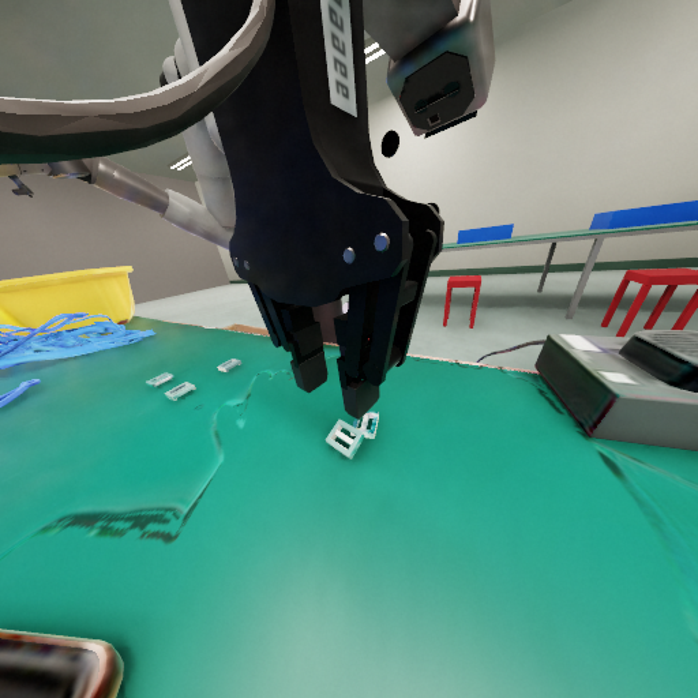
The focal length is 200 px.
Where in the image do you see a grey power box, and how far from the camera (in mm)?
[605,383], 108 mm

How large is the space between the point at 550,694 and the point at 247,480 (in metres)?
0.13

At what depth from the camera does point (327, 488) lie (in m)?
0.11

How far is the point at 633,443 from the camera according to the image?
11.0cm

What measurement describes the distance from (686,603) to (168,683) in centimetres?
16.2

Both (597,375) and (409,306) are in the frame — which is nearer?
(409,306)

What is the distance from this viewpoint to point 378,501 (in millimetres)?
98

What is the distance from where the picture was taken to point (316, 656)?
62 millimetres

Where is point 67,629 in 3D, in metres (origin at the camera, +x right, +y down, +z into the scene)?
(-0.101, 0.100, 0.073)

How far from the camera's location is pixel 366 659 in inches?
2.41

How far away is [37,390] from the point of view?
0.785ft

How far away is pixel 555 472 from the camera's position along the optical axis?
10.1 cm

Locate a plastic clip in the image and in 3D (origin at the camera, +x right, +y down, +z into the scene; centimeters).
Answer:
(360, 438), at (0.7, 5.3, 12.1)

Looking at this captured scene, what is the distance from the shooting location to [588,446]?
0.364ft

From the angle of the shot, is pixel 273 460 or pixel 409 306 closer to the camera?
pixel 409 306

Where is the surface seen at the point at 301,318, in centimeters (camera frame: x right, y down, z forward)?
(-2.3, -1.5, 9.9)

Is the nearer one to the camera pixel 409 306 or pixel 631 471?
pixel 409 306

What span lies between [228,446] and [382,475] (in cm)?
10.3

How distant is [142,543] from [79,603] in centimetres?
2.0
